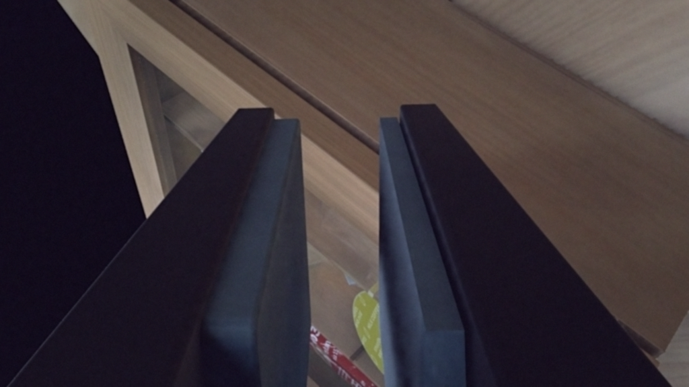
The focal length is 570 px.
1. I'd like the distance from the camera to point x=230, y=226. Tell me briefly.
That's 39 mm.
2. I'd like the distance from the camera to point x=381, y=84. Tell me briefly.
That's 185 mm.
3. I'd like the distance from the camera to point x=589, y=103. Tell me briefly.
That's 190 mm.
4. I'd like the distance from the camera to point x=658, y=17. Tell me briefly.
That's 171 mm.
